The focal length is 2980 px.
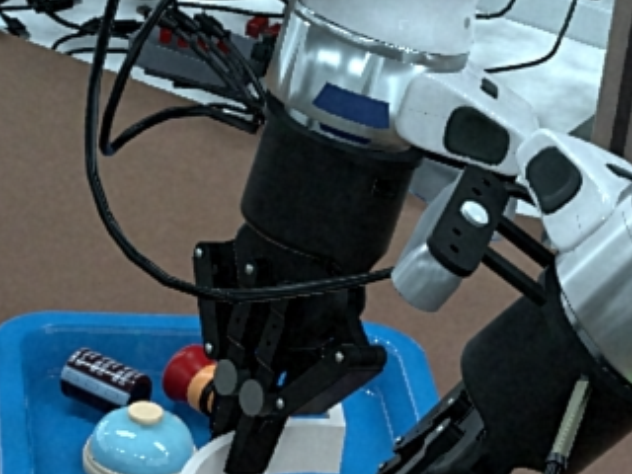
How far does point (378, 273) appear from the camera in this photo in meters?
1.348

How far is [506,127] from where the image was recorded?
4.534ft

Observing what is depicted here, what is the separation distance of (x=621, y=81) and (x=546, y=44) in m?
0.430

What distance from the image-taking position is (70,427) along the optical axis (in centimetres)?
177.5

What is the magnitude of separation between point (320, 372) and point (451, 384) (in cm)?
47.1

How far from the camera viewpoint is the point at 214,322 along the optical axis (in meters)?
1.473

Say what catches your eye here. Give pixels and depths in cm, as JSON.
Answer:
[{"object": "maroon electrolytic capacitor", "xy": [89, 374], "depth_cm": 177.8}]

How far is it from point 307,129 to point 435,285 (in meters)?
0.198

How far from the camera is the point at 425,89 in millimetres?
1373

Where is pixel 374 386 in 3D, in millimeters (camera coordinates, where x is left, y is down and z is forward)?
(-36, 92, 1848)

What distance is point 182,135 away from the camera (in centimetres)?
215.5

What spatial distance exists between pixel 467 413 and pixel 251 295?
12.0 cm

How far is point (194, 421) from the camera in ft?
5.894

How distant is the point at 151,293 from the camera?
194.1 centimetres

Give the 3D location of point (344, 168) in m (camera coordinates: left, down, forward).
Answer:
(-0.013, -0.032, 1.389)
